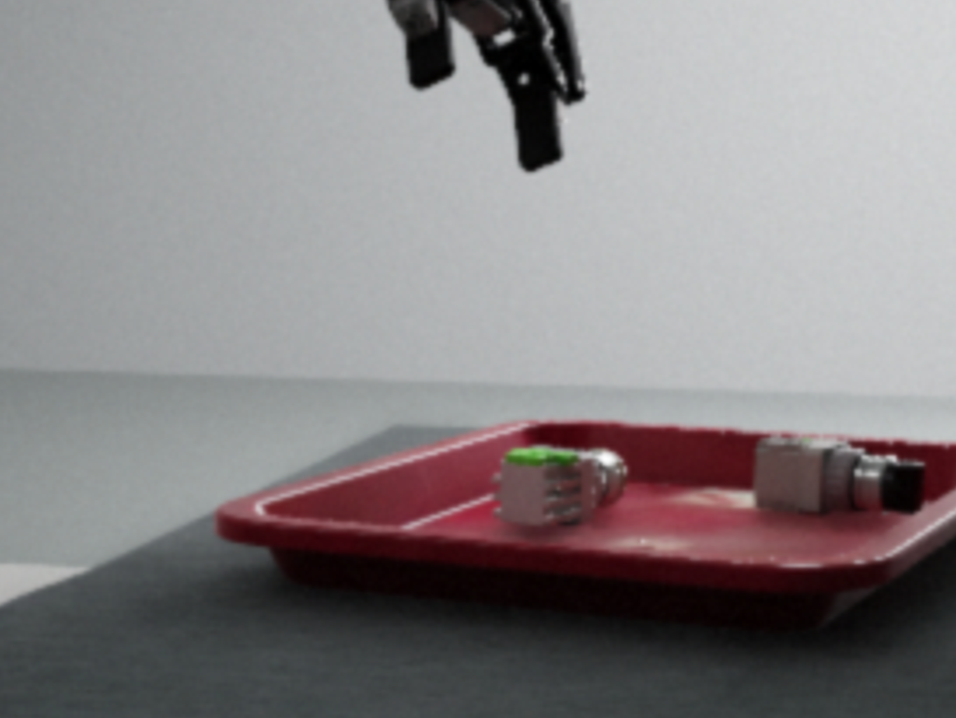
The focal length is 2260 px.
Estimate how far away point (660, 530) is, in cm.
93.4
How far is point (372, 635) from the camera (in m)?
0.76
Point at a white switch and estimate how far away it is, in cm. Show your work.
Position in the image: (779, 474)
Edge pixels: (753, 478), (923, 478)
Apparent size = 923 - 753 = 170 px
Real size: about 7.4 cm
Depth = focal length * real size / apparent size = 2260 * 7.4 / 170 = 98.4 cm
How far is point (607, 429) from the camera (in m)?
1.07
